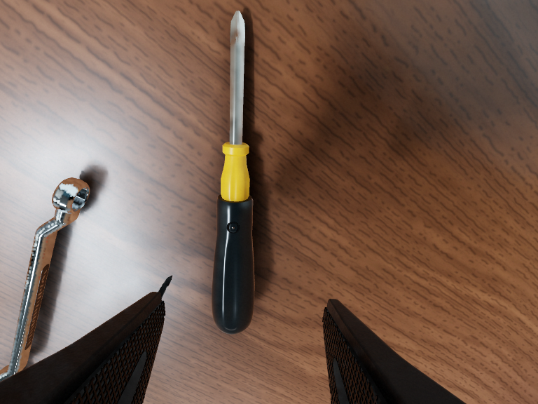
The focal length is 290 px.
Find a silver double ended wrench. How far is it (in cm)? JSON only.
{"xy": [42, 250], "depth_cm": 14.0}
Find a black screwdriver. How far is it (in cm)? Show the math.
Position in the image: (232, 219)
Edge pixels: (233, 17), (233, 334)
Size in pixels = 334 - 17 = 317 px
Actual size: about 14.4 cm
Distance = focal length * actual size / size in pixels = 290 * 14.4 / 317 = 13.2 cm
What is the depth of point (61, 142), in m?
0.134
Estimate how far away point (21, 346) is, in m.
0.162
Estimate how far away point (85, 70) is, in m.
0.123
